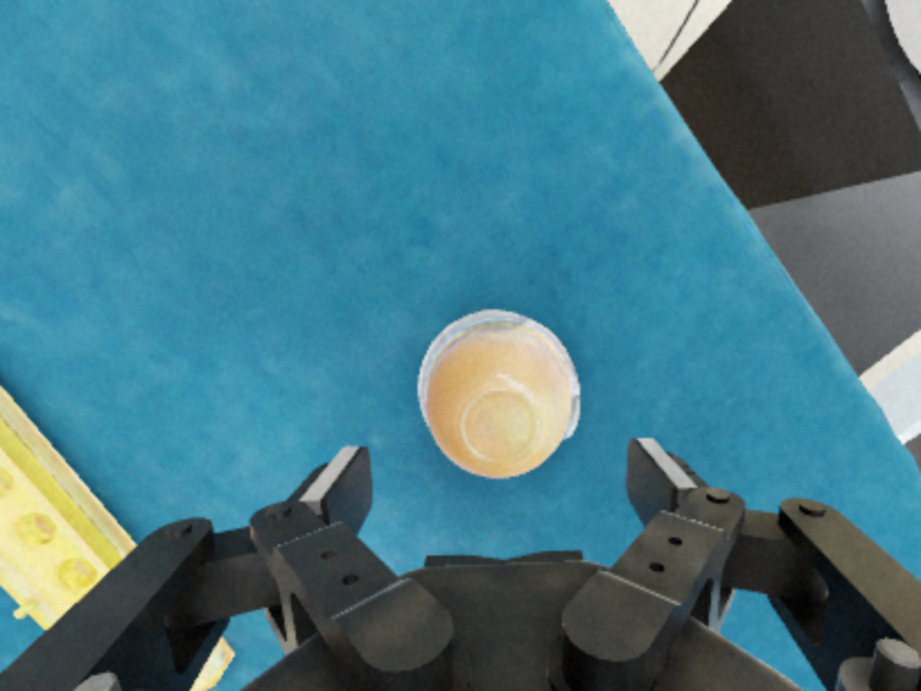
Q1. Which direction and how far sideways to align the fingertips with the spot at (25,421)?
A1. left 25.5 cm

Q2. Looking at the wrist feed, should the fingers be moved up or down to point at the spot at (579,240)?
A2. up

Q3. Right or left: which way to slide the gripper toward the spot at (554,324)?
A3. right

Q4. From fingertips to the cup, what's the distance?
A4. 4.4 cm

Q5. Does the spot at (579,240) lie left or right of the jaws?
A5. right

Q6. Advance the TCP 6 cm along its approach direction: would it remain short of the spot at (579,240)? Write 1 for yes and 0 for no.
A6. 1

Q7. Along the direction of approach, how far does the spot at (25,421) lie ahead of the tips?
A7. 9.6 cm

Q8. How far does the arm still need to advance before the fingertips are even with the spot at (554,324)?
A8. 10.2 cm

